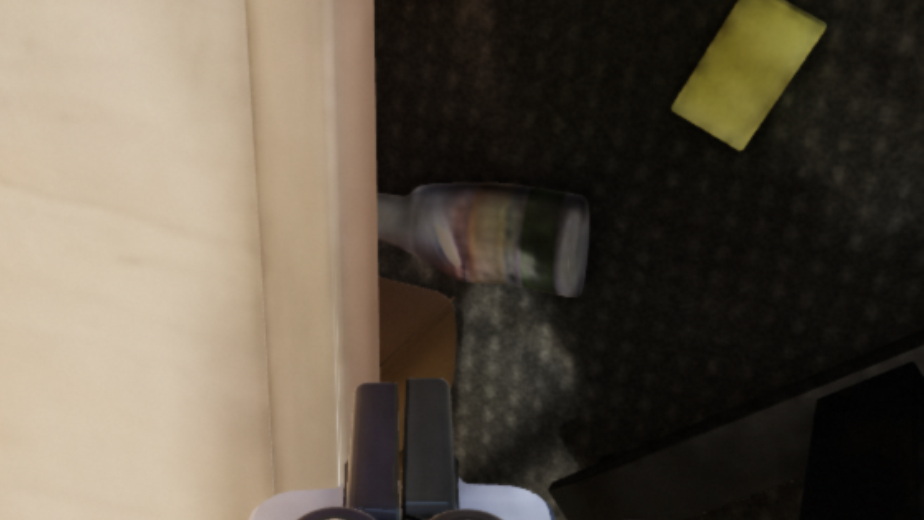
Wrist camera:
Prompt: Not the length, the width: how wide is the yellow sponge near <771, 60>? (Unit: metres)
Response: about 0.067m

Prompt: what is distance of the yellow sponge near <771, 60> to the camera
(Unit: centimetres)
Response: about 80.6cm

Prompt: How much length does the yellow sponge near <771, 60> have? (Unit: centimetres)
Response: about 11.5cm

